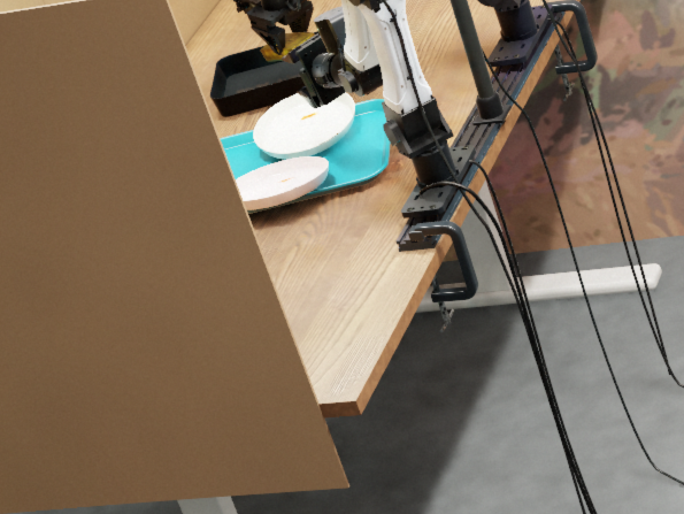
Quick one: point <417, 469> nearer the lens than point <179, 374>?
no
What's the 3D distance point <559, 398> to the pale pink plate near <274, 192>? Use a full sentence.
The straight-line distance between point <559, 398> and the pale pink plate near <274, 192> is 0.9 m.
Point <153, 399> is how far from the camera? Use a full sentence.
The camera sees point <153, 399> at a depth of 3.8 m.
